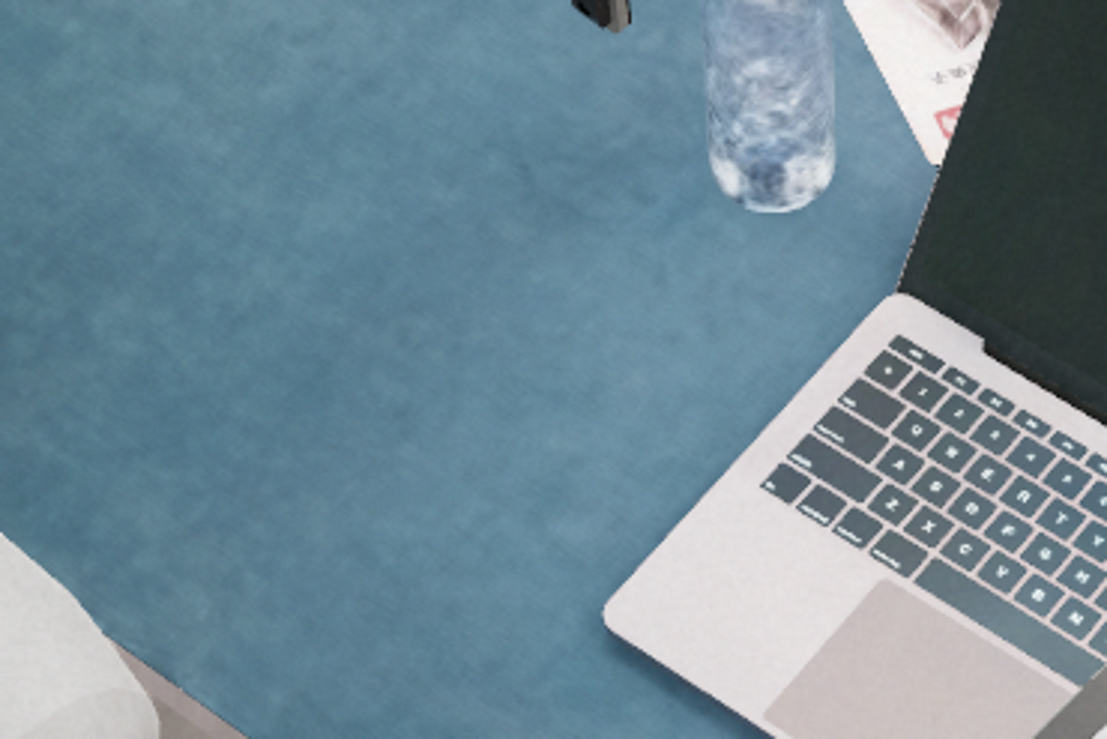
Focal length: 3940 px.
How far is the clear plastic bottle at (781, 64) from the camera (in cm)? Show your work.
Physical span ≈ 5.7 cm
Opposite edges: (703, 67), (834, 63)
Span in the image = sqrt((834 - 703)^2 + (67 - 63)^2) = 131 px
Distance = focal length * physical span / span in the image = 3940 * 5.7 / 131 = 171.4 cm
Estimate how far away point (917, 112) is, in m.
1.82
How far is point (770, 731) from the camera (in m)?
1.61
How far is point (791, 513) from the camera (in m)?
1.67
